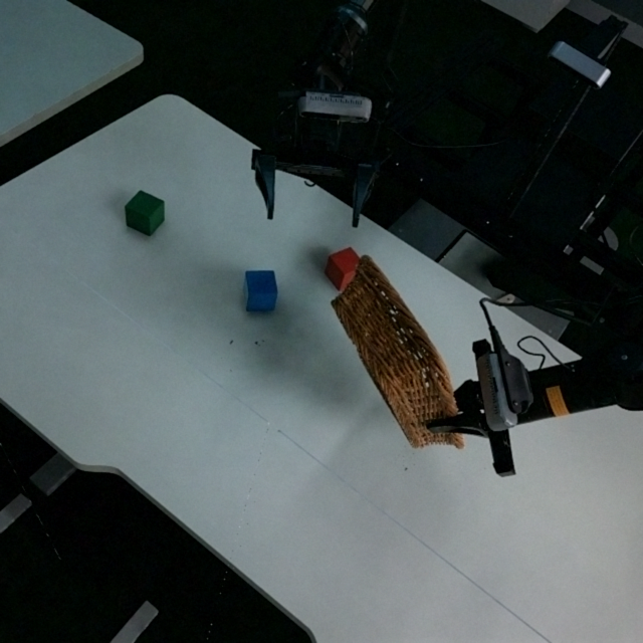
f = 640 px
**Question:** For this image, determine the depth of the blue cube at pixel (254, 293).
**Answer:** 104.7cm

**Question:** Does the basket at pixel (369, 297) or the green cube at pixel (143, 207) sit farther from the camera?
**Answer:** the green cube

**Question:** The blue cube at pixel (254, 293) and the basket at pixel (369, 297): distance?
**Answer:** 34.9cm

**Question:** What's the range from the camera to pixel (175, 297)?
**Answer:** 107.3cm

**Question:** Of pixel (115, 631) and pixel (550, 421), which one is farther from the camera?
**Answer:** pixel (115, 631)

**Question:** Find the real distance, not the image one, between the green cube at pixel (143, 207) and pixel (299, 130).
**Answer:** 39.7cm

